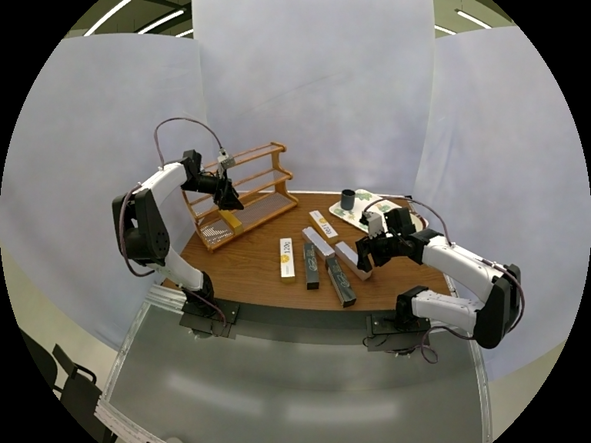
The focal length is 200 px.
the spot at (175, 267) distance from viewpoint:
387 mm
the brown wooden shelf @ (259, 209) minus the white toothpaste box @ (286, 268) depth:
307 mm
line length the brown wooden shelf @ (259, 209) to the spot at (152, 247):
715 mm
